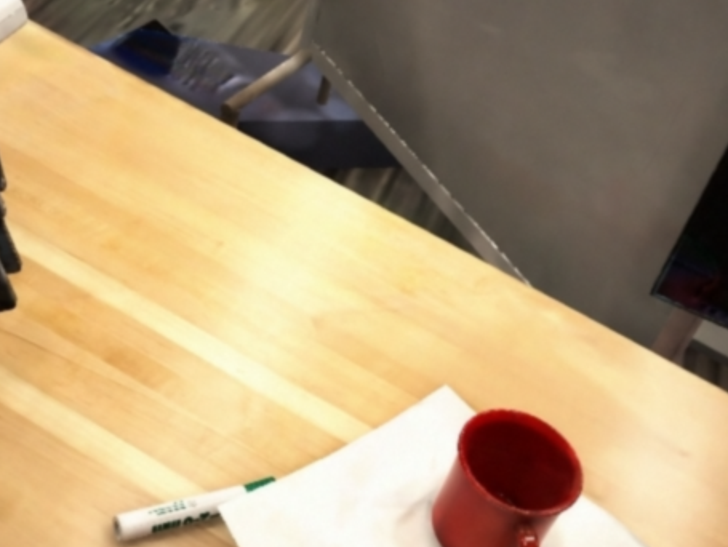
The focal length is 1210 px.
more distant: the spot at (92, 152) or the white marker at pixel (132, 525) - the spot at (92, 152)
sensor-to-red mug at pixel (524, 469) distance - 88 cm
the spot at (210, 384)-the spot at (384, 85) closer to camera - the spot at (210, 384)
